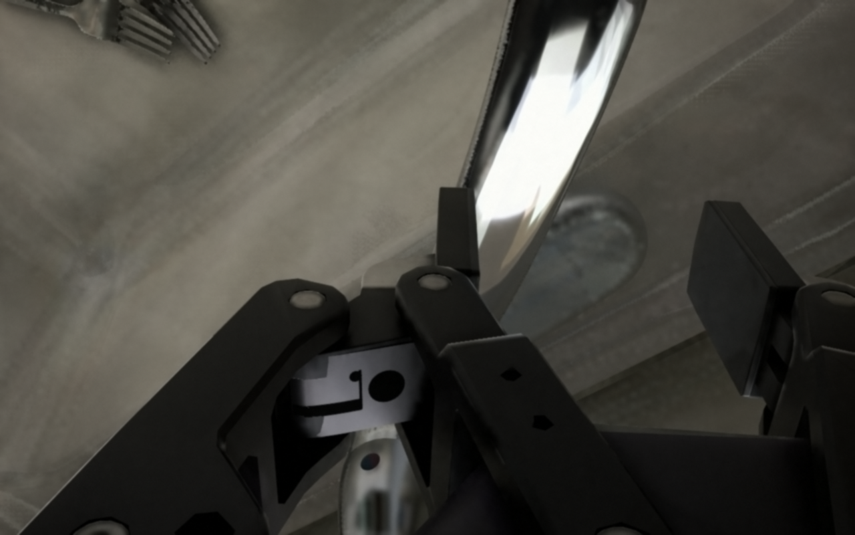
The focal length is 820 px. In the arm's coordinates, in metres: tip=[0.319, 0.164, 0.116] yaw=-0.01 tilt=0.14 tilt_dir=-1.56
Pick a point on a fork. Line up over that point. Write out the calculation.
Fork: at (95, 21)
Spot straight below the gripper: (568, 181)
Error right in the picture ≈ -0.245 m
Error up in the picture ≈ -0.089 m (measured in the arm's xy plane; from this camera angle, the point appears above the landing spot)
Picture right, in the arm's axes = (cos(yaw), sin(yaw)) = (cos(-0.01), sin(-0.01)) = (1.000, -0.010)
Picture up, in the arm's axes = (-sin(yaw), cos(yaw)) = (0.010, 1.000)
Move = error right · picture right + error up · picture up = -0.245 · (1.000, -0.010) + (-0.089) · (0.010, 1.000) = (-0.246, -0.087) m
New position = tip + move = (0.319, 0.164) + (-0.246, -0.087) = (0.073, 0.077) m
Length of the move = √((-0.246)² + (-0.087)²) = 0.261 m
Already lined up (within 0.02 m)? 0.261 ≥ 0.02, so no
